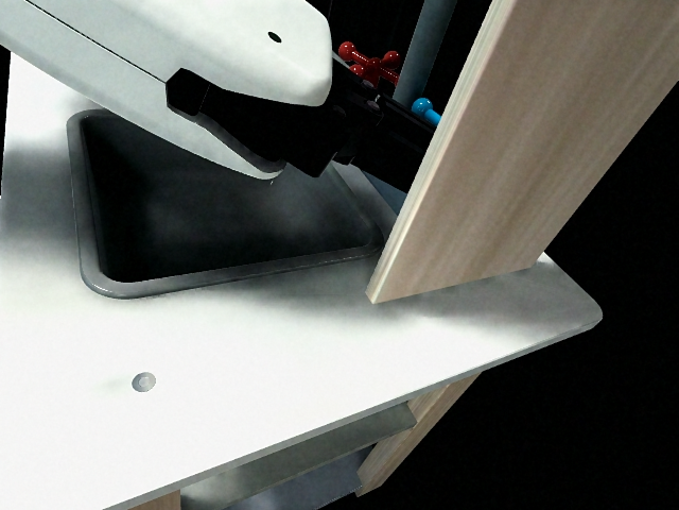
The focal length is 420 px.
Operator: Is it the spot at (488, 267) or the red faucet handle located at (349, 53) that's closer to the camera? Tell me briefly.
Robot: The spot at (488, 267), it seems.
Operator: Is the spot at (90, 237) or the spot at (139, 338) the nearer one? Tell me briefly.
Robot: The nearer one is the spot at (139, 338).
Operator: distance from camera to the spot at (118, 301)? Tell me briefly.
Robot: It's 17.4cm away.
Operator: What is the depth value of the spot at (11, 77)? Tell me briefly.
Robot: It's about 27.5cm away.
